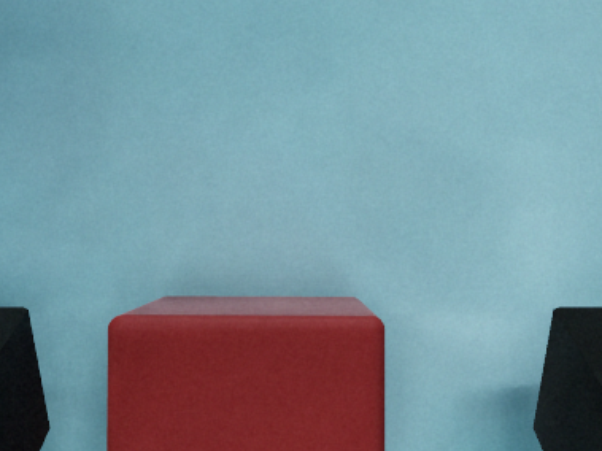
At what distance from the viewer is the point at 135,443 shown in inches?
3.41

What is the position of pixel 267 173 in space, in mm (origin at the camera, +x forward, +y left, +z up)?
(122, 6, 9)

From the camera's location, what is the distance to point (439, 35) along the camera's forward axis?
0.122 metres

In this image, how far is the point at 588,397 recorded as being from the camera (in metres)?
0.084

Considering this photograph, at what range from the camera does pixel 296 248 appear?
0.398ft

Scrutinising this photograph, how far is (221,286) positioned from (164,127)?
28mm

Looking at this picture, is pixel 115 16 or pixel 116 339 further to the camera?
pixel 115 16

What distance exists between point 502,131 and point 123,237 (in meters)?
0.066

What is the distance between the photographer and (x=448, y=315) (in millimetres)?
121

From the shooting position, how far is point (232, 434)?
87 millimetres

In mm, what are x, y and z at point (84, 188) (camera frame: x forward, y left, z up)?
(121, 36, 6)

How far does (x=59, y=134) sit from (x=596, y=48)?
91 mm

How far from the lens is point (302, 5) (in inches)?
4.81

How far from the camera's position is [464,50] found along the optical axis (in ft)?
0.401

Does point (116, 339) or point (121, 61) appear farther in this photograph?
point (121, 61)

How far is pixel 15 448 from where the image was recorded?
9.1cm

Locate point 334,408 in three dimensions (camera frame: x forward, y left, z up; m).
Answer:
(0.087, -0.004, -0.022)

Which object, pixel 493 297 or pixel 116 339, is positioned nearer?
pixel 116 339

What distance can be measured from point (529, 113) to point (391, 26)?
0.028 meters

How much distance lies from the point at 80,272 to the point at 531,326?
7.6 cm

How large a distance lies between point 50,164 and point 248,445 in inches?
2.43
